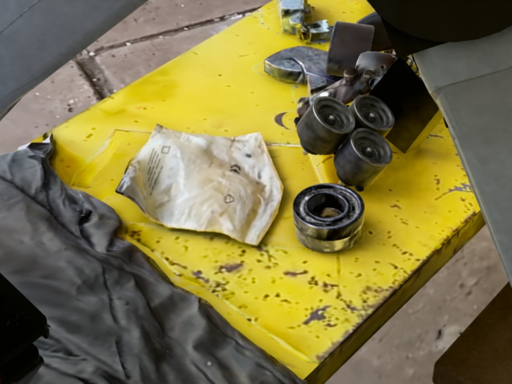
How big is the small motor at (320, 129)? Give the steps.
Real span ≈ 4.9 cm
Edge pixels: (302, 147), (347, 106)
Apparent span = √((347 - 302)² + (147 - 106)²) = 61 px
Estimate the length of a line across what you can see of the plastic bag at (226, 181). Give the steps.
Real span ≈ 13.1 cm
Edge pixels: (128, 162), (282, 193)
Apparent span = √((282 - 128)² + (193 - 162)²) = 157 px
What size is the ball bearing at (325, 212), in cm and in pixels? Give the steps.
Real span ≈ 5.4 cm
Edge pixels: (293, 212), (364, 212)
Apparent span = 364 - 293 = 71 px
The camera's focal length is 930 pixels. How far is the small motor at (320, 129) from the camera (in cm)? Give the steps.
Depth = focal length × real span / apparent span = 930 × 4.9 / 61 = 74.7 cm
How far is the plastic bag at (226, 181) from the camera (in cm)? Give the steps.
Depth = focal length × real span / apparent span = 930 × 13.1 / 157 = 77.6 cm
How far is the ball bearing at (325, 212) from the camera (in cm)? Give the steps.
Depth = focal length × real span / apparent span = 930 × 5.4 / 71 = 70.7 cm
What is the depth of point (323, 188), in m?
0.726
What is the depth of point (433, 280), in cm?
140.5
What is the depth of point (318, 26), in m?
0.946
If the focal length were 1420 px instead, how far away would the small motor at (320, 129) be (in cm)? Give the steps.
Depth = focal length × real span / apparent span = 1420 × 4.9 / 61 = 114.1 cm
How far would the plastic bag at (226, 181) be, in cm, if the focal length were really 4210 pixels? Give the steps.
Depth = focal length × real span / apparent span = 4210 × 13.1 / 157 = 351.3 cm
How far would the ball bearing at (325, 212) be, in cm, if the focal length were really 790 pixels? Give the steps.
Depth = focal length × real span / apparent span = 790 × 5.4 / 71 = 60.1 cm
